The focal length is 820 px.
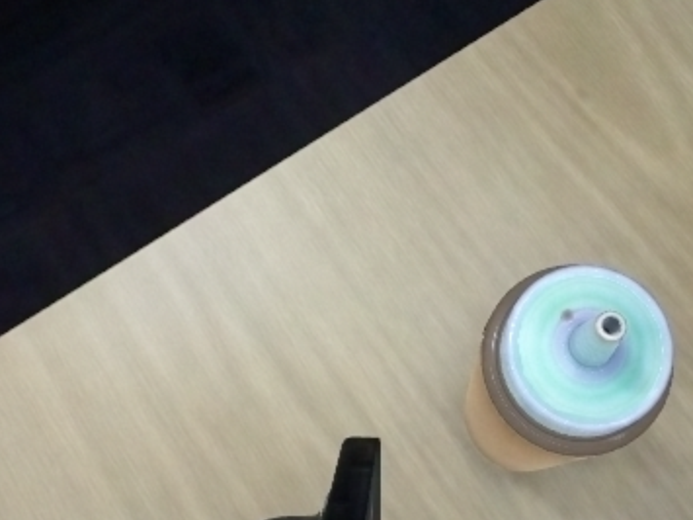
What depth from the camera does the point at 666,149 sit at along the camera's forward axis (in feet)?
1.155

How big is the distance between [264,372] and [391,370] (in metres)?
0.052

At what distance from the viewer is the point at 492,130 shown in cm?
36.2

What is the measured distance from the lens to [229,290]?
353mm

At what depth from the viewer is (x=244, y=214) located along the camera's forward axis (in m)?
0.362

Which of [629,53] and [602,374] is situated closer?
[602,374]

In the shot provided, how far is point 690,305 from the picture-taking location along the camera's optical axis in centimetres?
33.2

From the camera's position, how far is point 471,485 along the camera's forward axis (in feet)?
1.055

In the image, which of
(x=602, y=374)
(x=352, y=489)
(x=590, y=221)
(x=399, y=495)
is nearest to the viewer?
(x=352, y=489)

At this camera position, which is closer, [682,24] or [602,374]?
[602,374]

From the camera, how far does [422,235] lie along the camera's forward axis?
352mm

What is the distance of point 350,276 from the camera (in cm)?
35.0

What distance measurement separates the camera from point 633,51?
1.201 feet

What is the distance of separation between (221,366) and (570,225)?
0.159 m

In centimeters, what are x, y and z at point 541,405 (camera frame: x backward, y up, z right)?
(-18.0, -3.3, 4.4)

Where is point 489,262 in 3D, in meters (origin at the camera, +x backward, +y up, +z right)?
(-0.346, -0.001, 0.061)

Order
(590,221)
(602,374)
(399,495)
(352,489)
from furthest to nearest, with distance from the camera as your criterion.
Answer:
(590,221), (399,495), (602,374), (352,489)

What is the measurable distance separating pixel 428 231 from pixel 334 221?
0.133 ft

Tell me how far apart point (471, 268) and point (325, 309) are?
0.211ft

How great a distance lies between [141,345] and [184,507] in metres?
0.069

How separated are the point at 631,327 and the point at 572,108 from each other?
200 millimetres

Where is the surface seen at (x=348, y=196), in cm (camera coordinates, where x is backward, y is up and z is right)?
(-36.0, 2.7, 0.1)

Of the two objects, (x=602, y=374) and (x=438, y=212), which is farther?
(x=438, y=212)
